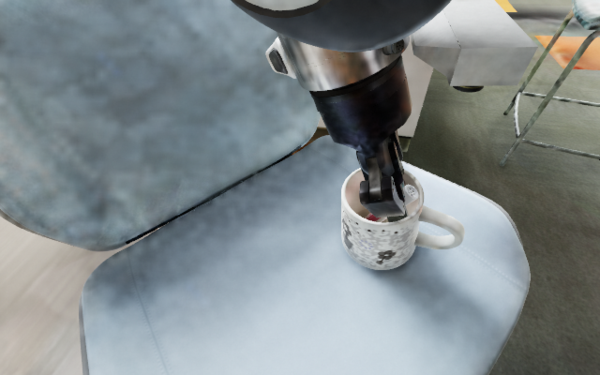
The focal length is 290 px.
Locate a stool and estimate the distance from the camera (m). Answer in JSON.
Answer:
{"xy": [588, 9], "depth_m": 0.991}

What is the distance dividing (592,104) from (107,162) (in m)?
1.99

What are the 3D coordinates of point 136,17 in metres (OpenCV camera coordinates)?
(-0.196, -0.204, 0.346)

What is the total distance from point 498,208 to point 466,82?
0.859 ft

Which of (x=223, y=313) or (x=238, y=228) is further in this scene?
(x=238, y=228)

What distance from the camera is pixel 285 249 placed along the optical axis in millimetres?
399

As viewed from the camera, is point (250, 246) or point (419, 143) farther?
point (419, 143)

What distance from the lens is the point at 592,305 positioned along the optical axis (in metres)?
0.90

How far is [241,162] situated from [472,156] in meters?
1.31

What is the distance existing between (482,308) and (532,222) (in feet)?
3.45

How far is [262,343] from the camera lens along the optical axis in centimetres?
31.4

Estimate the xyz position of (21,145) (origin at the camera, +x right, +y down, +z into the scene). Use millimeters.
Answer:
(-296, -44, 306)

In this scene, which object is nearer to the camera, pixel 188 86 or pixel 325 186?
pixel 188 86

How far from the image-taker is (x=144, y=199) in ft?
1.36

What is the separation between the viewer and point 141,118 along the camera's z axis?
1.239 feet

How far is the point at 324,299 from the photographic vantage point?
34.8 centimetres

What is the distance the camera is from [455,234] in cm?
30.0

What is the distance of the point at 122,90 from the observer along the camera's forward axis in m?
0.36
